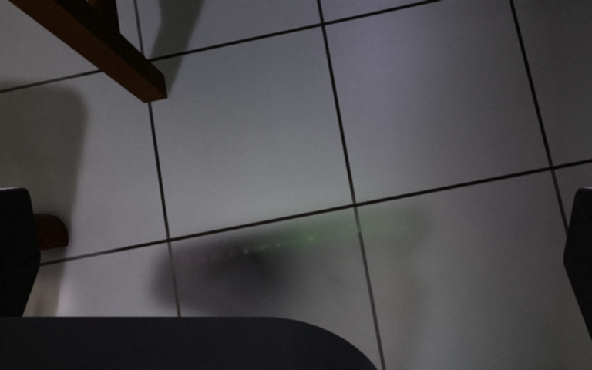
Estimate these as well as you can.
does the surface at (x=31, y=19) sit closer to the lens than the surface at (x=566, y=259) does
No
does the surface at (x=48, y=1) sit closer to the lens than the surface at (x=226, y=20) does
Yes
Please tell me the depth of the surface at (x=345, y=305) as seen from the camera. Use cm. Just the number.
88.4
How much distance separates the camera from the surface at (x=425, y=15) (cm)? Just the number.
92.8
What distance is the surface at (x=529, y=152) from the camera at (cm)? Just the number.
88.3
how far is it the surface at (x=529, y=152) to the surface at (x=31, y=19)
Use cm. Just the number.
76.8
